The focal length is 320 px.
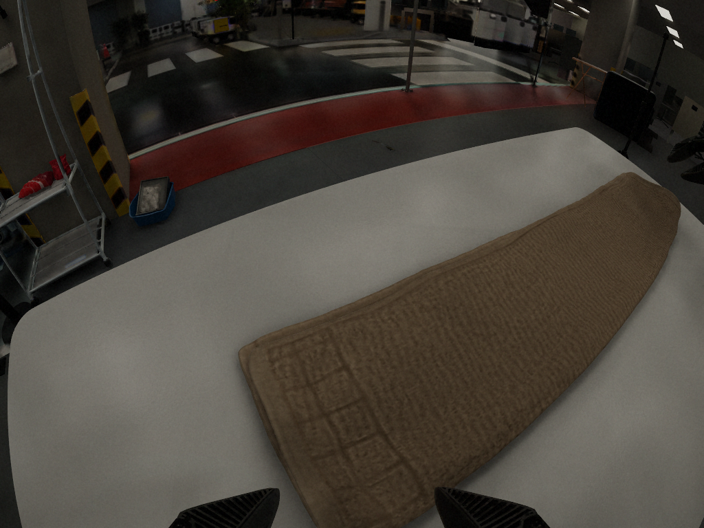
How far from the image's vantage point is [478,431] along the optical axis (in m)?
0.193

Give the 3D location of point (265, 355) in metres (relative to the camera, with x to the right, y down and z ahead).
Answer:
(-0.064, 0.068, 0.227)

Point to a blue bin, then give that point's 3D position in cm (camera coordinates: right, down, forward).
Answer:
[152,217], at (-107.3, -25.0, 150.1)

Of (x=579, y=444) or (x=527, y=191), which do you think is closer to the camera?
(x=579, y=444)

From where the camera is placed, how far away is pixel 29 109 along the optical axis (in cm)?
88.5

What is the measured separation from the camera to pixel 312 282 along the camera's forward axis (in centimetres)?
29.2

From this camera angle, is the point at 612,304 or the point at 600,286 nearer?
the point at 612,304

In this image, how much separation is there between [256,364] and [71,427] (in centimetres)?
18.7

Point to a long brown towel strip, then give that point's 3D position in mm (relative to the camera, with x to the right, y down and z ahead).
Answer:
(401, 358), at (37, 71, 232)

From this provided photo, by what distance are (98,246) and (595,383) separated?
179.3 centimetres

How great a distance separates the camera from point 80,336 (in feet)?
0.764

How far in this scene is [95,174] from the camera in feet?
4.427

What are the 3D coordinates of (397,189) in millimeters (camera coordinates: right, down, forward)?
(57, -93, 393)

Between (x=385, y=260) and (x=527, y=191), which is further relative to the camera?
(x=527, y=191)

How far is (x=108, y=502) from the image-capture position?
144 millimetres

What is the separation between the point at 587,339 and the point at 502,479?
152mm

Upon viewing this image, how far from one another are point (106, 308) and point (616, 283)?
0.561 m

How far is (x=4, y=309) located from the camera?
0.930 m

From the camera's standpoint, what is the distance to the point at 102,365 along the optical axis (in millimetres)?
218

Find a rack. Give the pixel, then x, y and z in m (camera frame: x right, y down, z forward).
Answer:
[53, 259], at (-1.633, -0.024, 1.235)
